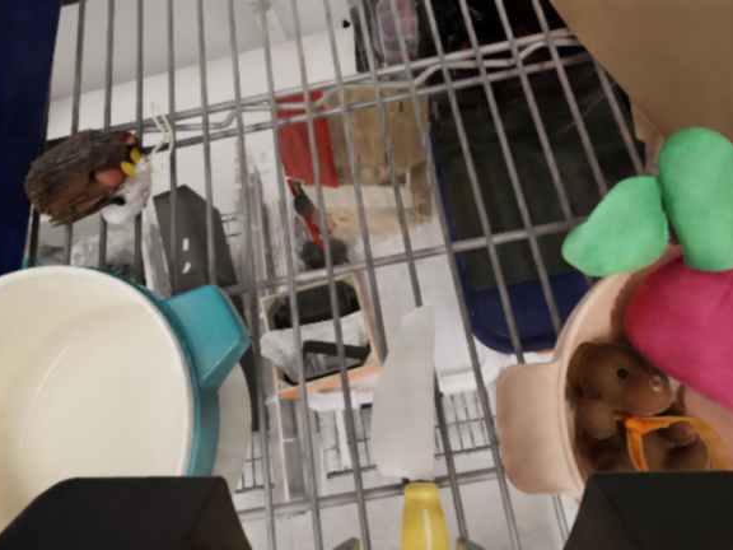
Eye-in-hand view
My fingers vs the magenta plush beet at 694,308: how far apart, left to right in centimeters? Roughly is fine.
right by 9 cm
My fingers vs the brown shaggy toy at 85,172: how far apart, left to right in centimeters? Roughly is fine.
left by 15 cm
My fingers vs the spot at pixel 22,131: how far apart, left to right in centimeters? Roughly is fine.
left by 21 cm
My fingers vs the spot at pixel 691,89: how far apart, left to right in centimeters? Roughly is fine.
right by 12 cm
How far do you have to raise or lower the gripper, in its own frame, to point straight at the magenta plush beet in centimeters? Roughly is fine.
up by 8 cm
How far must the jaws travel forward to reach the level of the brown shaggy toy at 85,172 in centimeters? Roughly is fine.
9 cm
